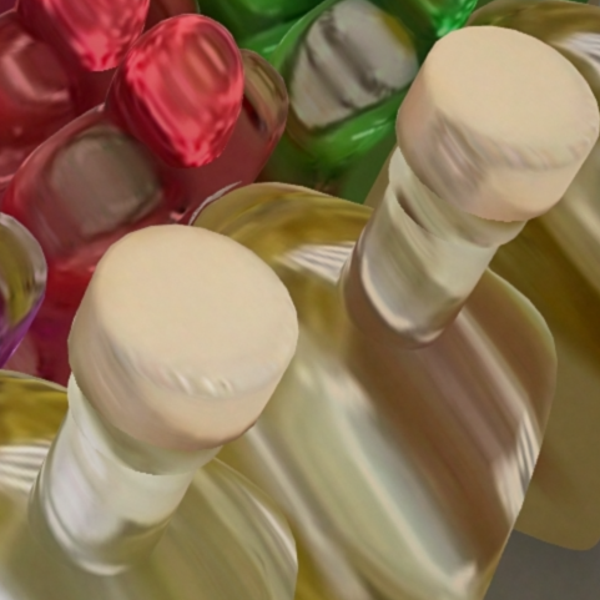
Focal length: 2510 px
Question: So how much further back is the spot at x=112, y=124 than the spot at x=14, y=437, then? Use a full sentence.
Answer: The additional distance from the camera to the spot at x=112, y=124, beyond the spot at x=14, y=437, is 80 mm.

Question: So how much further back is the spot at x=425, y=548 than the spot at x=255, y=346, then? Use a full sentence.
Answer: The additional distance from the camera to the spot at x=425, y=548, beyond the spot at x=255, y=346, is 88 mm.

Question: What distance separates the spot at x=401, y=460 from the camera? Use a full sentence.
Answer: From where the picture was taken, the spot at x=401, y=460 is about 461 mm away.

Question: What's the distance to the spot at x=81, y=551 from the camera position? Use a full sentence.
Answer: The distance from the camera to the spot at x=81, y=551 is 407 mm.

